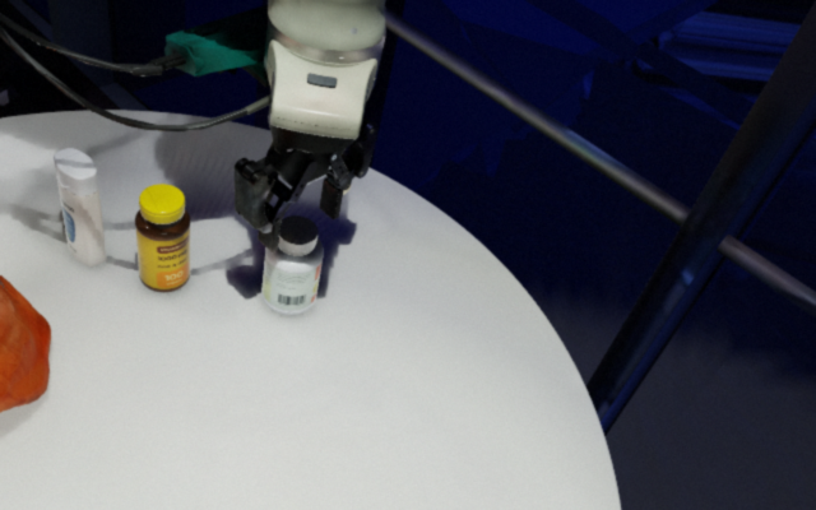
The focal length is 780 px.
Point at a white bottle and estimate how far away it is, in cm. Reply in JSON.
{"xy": [301, 281], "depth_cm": 75.3}
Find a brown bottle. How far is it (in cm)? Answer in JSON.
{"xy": [160, 241], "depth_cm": 72.5}
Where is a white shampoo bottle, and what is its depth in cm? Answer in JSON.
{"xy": [87, 214], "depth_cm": 73.3}
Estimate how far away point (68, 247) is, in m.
0.796
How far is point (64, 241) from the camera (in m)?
0.801
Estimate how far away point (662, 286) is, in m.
1.311
